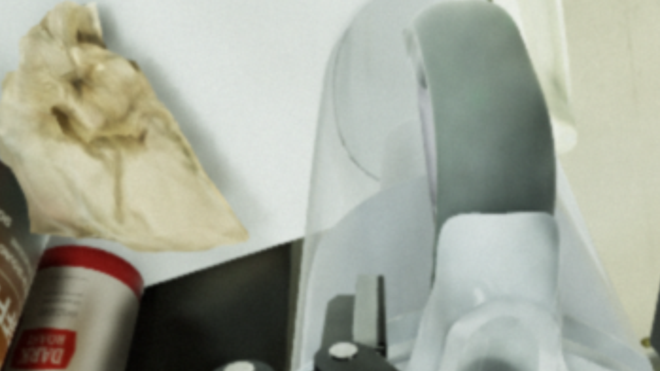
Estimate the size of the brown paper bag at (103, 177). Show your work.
Real size ≈ 14.0 cm
Edges: (19, 45), (152, 253)
Size in the image = √((152 - 19)² + (253 - 45)²) = 247 px
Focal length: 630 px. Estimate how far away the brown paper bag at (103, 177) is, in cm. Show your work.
Distance = focal length × real size / size in the image = 630 × 14.0 / 247 = 35.7 cm
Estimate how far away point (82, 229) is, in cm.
40.4
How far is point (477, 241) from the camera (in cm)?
16.1
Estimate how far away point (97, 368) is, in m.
0.461
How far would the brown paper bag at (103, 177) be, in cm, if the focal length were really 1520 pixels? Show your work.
Distance = focal length × real size / size in the image = 1520 × 14.0 / 247 = 86.2 cm
